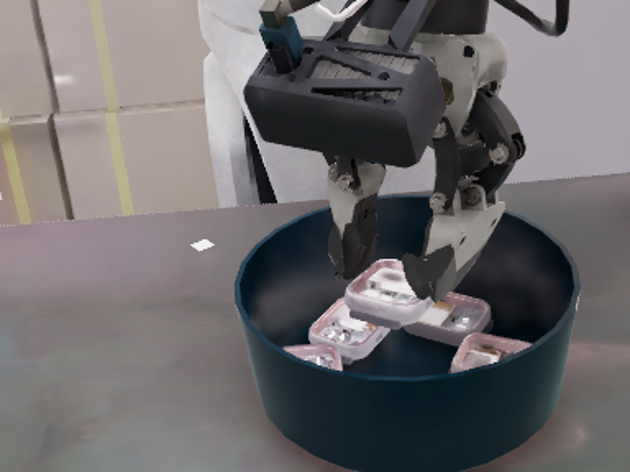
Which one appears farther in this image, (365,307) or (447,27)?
(365,307)

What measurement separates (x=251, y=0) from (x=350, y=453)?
37.8 cm

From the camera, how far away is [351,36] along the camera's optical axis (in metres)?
0.477

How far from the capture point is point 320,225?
62.1cm

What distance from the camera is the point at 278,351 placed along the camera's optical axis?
1.646 ft

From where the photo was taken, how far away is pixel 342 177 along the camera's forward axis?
49.6 cm

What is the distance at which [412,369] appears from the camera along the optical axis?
1.941 ft

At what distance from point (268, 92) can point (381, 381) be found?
15.7 cm

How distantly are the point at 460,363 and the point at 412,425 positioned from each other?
0.098 meters

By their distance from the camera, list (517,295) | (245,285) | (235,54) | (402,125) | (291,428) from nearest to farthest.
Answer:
(402,125) < (291,428) < (245,285) < (517,295) < (235,54)

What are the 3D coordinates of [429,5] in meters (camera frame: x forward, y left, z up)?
(0.404, -0.043, 0.088)

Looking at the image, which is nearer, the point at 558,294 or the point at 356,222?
the point at 356,222

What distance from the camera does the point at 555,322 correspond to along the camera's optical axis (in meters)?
0.574

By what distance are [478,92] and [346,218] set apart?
9.0cm

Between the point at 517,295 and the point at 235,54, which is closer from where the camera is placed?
the point at 517,295

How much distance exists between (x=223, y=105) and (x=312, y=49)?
0.473 metres

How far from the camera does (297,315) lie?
62.8cm

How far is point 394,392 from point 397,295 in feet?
0.163

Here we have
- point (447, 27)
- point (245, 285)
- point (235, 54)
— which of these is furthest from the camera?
point (235, 54)

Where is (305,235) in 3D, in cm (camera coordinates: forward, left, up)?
(61.7, 0.5, 0.0)

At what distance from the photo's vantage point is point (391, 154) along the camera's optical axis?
0.379 m

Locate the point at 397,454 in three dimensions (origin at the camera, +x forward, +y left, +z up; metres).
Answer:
(0.505, -0.039, -0.104)

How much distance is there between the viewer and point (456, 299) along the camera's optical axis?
63.1 cm
